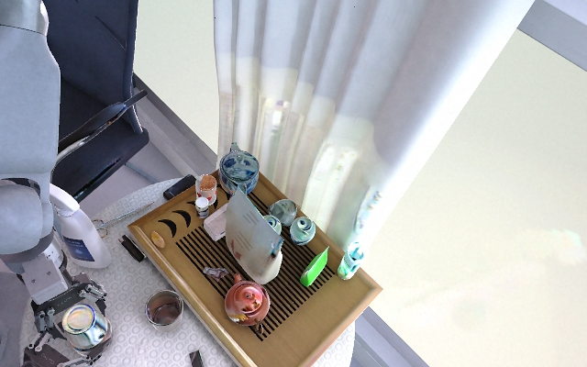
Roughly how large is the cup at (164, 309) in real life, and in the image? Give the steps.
Actual size ≈ 8.6 cm
Endpoints: (164, 289), (164, 333)
Apparent size = 333 - 289 = 44 px
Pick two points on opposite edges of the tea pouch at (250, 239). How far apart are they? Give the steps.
Actual size ≈ 16.7 cm
Endpoints: (226, 211), (278, 272)
Apparent size = √((278 - 226)² + (272 - 211)²) = 80 px
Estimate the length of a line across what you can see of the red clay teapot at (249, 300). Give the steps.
Actual size ≈ 8.4 cm
Endpoints: (239, 324), (258, 283)
Apparent size = √((258 - 239)² + (324 - 283)²) = 45 px
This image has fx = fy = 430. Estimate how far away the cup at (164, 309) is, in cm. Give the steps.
Depth = focal length × actual size / apparent size = 430 × 8.6 / 44 = 84.0 cm
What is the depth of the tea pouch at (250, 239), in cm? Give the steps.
Depth = focal length × actual size / apparent size = 430 × 16.7 / 80 = 89.8 cm
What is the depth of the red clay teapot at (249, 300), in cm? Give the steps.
Depth = focal length × actual size / apparent size = 430 × 8.4 / 45 = 80.3 cm
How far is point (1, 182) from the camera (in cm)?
60.0
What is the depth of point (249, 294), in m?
0.811
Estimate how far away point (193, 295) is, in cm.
85.7
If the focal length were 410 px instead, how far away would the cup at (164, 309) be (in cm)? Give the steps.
Depth = focal length × actual size / apparent size = 410 × 8.6 / 44 = 80.1 cm
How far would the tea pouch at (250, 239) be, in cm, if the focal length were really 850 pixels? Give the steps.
Depth = focal length × actual size / apparent size = 850 × 16.7 / 80 = 177.4 cm
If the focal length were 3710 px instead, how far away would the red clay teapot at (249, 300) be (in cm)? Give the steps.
Depth = focal length × actual size / apparent size = 3710 × 8.4 / 45 = 692.5 cm
